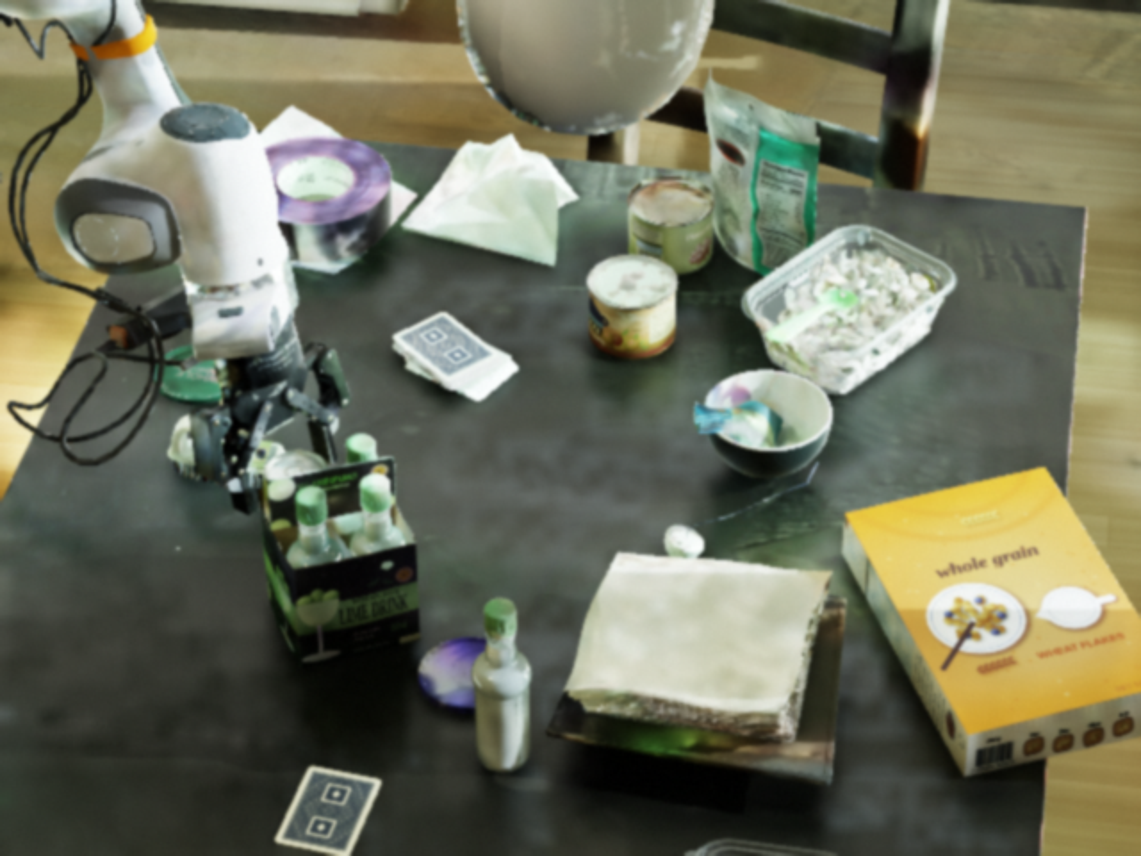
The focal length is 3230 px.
Checking: how far is the dark bowl at (801, 441) from the food can at (685, 239)? Roughly is fine. Use a full sentence. Answer: The real-world distance between the dark bowl at (801, 441) and the food can at (685, 239) is approximately 0.3 metres.
Need depth of the green capped bottle at (500, 733) from the camera. Roughly is fine. Use a full sentence. Answer: The depth of the green capped bottle at (500, 733) is 2.6 metres.
is the green capped bottle at (500, 733) thinner than 0.021 metres across
Reply YES or NO. Answer: NO
